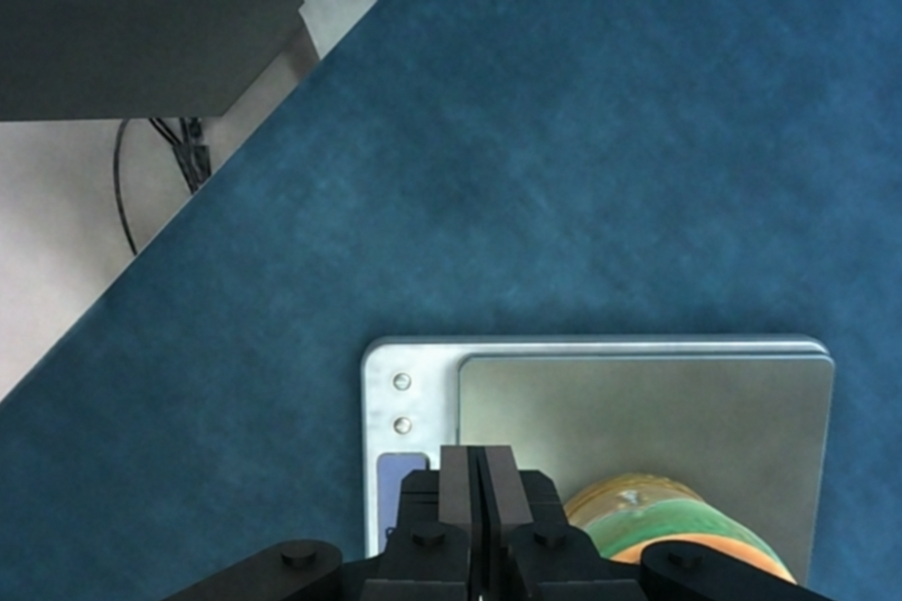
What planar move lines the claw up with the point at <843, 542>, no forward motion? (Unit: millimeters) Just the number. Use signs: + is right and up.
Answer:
112, -50
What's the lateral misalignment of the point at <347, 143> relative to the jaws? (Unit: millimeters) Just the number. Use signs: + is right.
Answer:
-30
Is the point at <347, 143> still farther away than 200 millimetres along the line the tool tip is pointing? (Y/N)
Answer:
N
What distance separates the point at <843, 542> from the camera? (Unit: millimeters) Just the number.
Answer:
263
